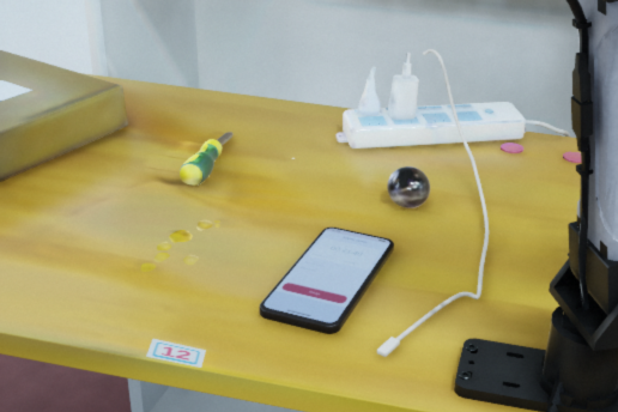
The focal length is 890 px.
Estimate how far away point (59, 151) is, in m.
1.07
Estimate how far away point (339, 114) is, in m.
1.24
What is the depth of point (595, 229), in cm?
64.7
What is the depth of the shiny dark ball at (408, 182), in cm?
97.5
